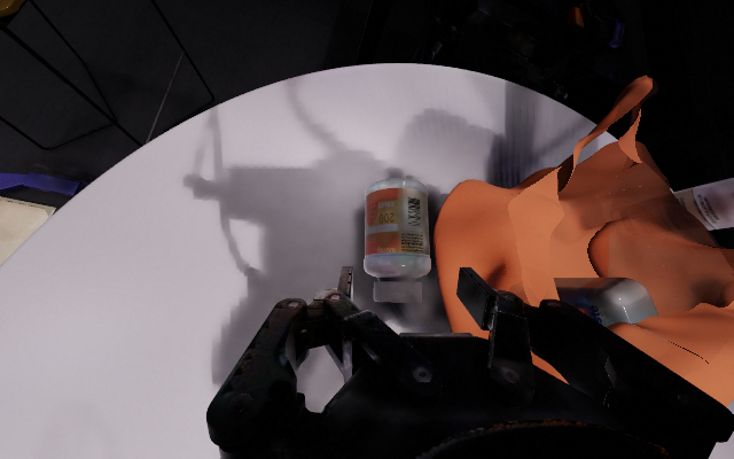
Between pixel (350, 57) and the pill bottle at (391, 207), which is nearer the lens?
the pill bottle at (391, 207)
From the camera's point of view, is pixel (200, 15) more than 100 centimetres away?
yes
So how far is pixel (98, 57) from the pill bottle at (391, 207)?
179.2 centimetres
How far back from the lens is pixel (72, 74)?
112.4 centimetres
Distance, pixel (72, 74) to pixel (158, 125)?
40.8 centimetres
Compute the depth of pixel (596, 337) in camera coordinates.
9.4 centimetres
